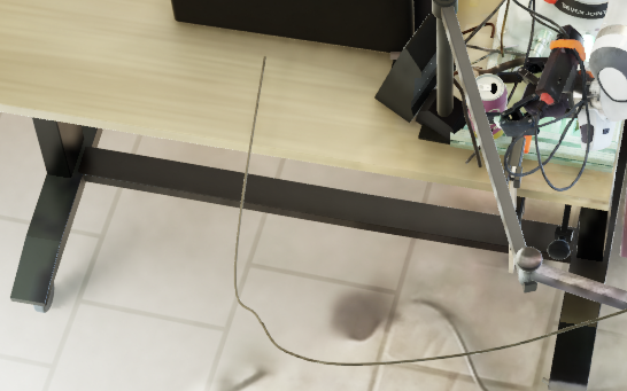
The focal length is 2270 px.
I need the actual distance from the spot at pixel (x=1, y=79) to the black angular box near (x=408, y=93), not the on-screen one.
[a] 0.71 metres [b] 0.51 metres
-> a
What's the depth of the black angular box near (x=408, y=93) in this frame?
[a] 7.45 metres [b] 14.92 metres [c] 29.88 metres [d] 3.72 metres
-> d
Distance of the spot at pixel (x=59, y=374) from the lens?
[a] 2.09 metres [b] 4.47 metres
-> b
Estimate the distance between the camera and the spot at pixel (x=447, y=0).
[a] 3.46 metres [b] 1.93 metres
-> a
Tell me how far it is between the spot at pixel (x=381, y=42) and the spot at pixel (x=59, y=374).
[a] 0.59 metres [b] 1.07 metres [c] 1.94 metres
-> b
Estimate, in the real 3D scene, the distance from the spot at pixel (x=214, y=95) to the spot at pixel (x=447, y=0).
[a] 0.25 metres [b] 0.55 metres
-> b
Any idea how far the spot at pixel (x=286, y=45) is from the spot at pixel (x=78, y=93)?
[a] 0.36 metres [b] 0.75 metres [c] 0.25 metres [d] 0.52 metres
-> a
